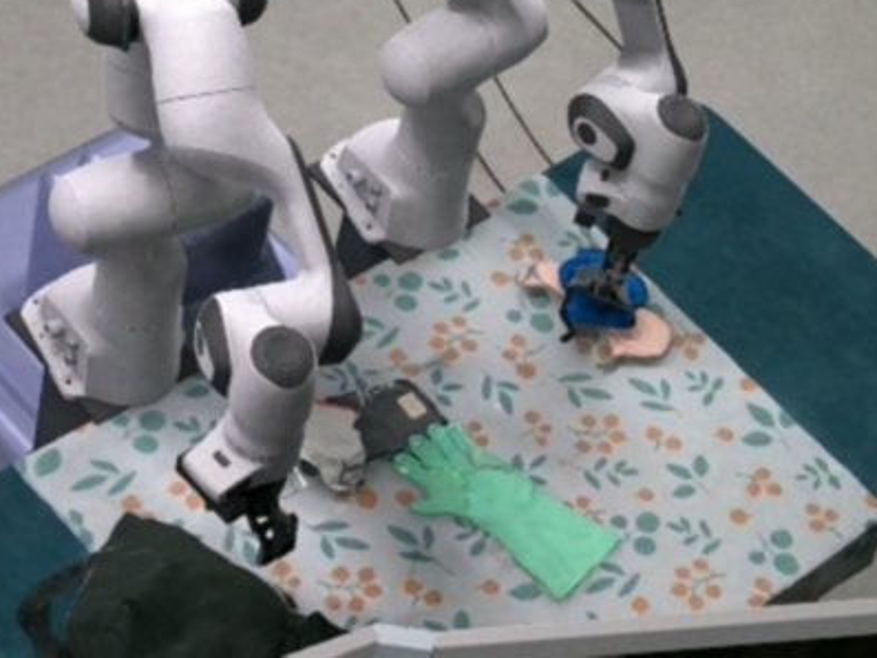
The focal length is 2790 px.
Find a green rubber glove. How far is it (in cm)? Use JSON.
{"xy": [471, 469], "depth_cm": 356.4}
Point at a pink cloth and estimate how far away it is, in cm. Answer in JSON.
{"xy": [641, 341], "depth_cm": 376.7}
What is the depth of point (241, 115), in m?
2.97
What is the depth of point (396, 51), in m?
3.51
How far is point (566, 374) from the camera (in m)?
3.71
